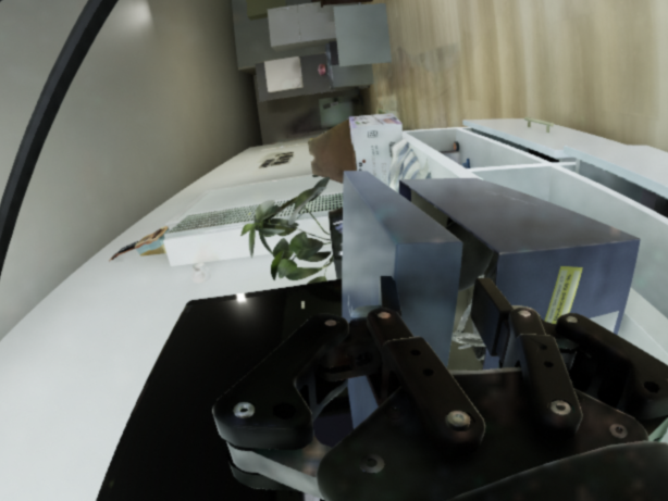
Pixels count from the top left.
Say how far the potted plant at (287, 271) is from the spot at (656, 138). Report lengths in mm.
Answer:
1047 mm
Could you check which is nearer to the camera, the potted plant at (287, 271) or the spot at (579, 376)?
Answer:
the spot at (579, 376)
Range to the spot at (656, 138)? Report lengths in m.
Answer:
0.568 m
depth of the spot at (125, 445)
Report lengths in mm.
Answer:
443 mm
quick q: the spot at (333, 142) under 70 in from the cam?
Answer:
yes
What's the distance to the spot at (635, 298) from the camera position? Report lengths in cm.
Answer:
20.1 cm
